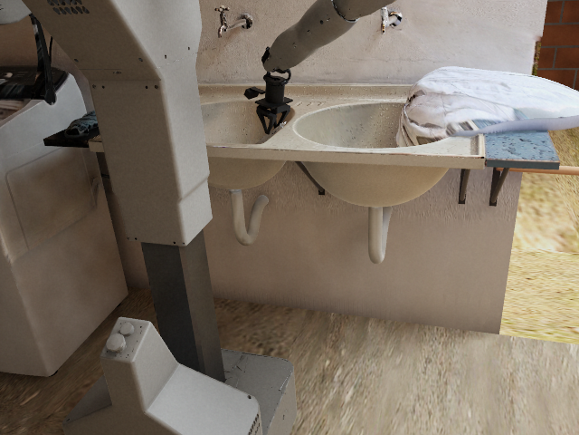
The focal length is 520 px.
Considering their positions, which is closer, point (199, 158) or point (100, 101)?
point (100, 101)

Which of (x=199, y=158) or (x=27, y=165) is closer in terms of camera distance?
(x=199, y=158)

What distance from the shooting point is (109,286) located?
2298 mm

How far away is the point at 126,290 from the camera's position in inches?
95.62

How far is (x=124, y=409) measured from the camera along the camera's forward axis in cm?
120.4

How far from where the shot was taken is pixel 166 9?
1.058 meters

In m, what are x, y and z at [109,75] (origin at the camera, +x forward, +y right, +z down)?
(1.083, -0.371, -0.293)

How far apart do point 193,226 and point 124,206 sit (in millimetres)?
167

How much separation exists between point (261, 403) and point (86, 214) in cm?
110.9

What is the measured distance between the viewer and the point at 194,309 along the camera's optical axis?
1.353m

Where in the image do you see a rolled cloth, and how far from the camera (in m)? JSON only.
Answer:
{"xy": [74, 130], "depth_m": 1.532}

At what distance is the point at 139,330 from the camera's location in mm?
1172

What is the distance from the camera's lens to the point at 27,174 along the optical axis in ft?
5.900

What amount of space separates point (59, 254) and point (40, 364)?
1.365 feet

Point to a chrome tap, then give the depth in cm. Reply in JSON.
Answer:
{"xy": [243, 22], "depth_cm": 179.3}

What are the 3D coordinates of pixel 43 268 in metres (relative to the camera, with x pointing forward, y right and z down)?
(1.903, -0.893, 0.186)

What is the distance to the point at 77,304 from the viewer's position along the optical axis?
209.9 centimetres

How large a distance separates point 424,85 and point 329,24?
347mm

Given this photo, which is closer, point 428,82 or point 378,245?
point 428,82
